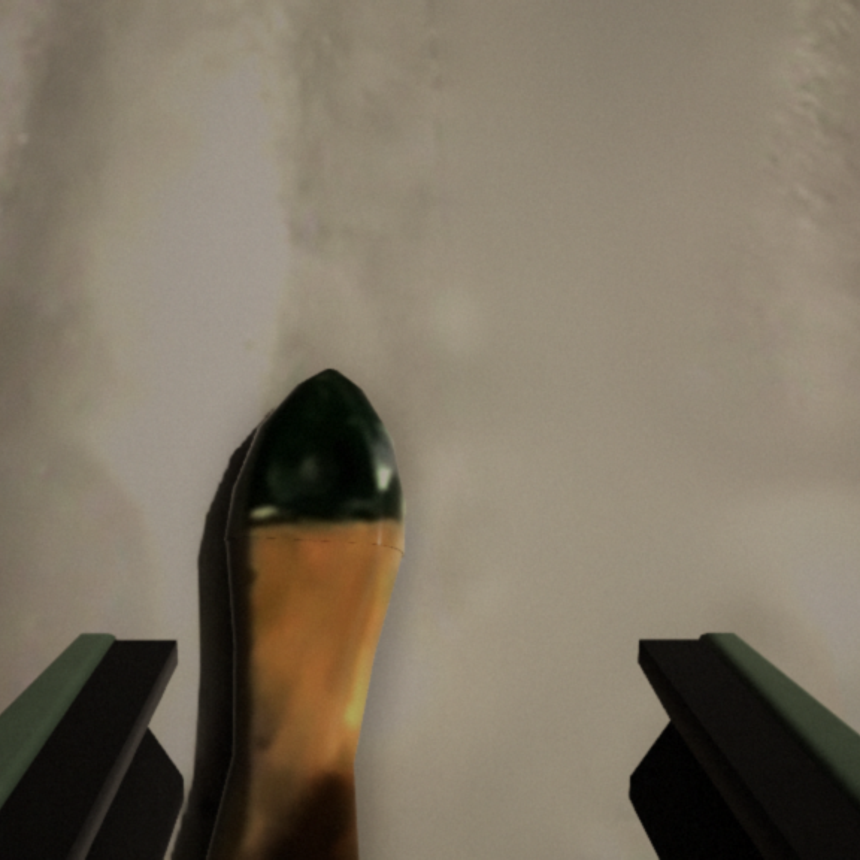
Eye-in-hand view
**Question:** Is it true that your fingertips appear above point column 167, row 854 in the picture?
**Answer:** yes

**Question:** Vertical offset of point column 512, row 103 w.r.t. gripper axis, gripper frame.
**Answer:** 9.9 cm up

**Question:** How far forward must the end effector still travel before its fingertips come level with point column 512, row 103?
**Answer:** around 14.2 cm

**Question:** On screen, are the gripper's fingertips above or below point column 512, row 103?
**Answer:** below

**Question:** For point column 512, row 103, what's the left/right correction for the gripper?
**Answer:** 3.5 cm right

